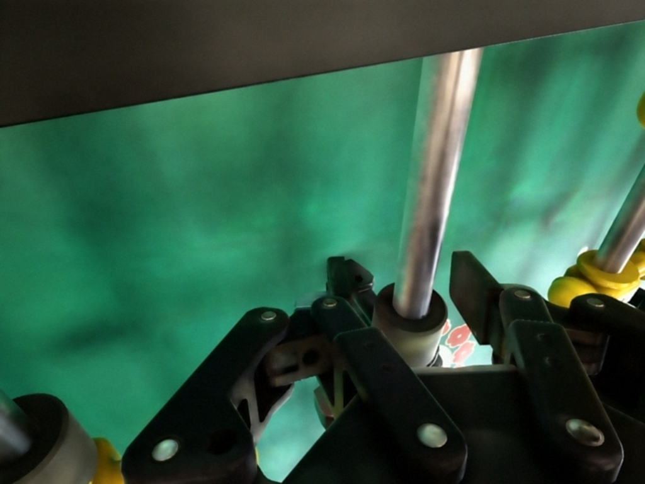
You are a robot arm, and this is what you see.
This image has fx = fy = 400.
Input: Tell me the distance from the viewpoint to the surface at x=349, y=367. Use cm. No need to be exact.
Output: 9 centimetres
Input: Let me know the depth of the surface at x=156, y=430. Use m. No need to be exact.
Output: 0.08 metres
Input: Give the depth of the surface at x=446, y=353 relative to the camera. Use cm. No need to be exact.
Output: 40 centimetres
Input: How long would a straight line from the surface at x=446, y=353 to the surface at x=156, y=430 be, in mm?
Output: 365 millimetres
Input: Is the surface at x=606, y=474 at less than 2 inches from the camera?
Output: no
